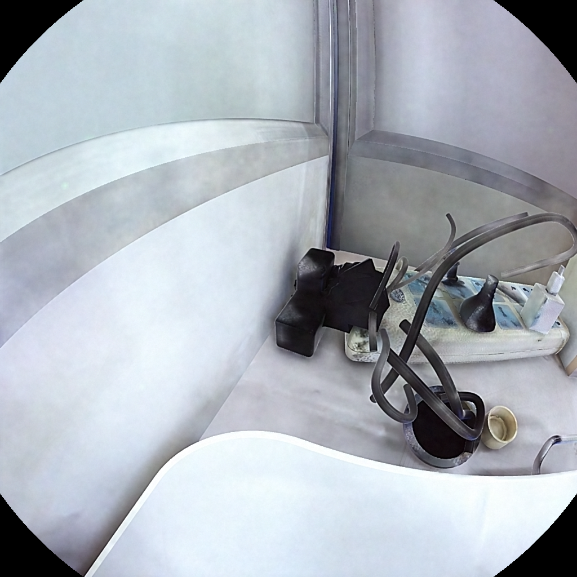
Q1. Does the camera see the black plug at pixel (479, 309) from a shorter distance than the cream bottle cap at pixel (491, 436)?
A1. nope

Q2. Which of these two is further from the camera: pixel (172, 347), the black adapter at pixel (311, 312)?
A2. The black adapter at pixel (311, 312) lies farther out.

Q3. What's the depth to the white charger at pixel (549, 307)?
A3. I'd estimate 124mm.

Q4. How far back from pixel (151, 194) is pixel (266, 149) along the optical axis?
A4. I'd say 56mm.

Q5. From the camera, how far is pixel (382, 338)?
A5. Roughly 124mm from the viewpoint.

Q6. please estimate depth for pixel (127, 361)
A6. It's about 71mm away.

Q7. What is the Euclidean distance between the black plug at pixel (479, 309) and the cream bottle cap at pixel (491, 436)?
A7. It's about 96mm.

